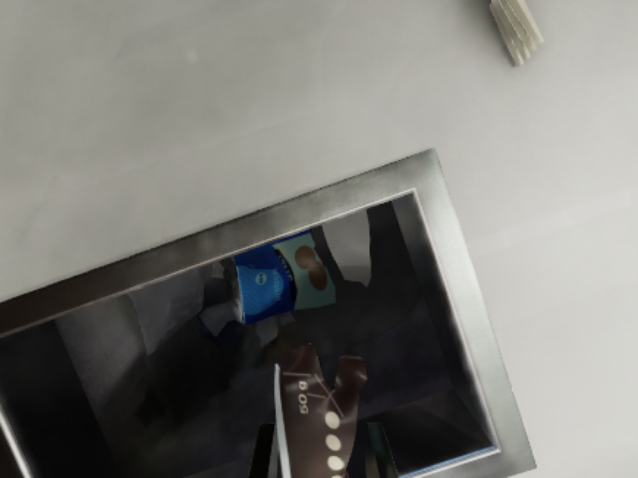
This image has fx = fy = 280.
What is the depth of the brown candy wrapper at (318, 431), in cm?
11.3
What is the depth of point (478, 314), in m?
0.15
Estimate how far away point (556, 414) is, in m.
0.16
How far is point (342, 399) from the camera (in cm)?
11.6
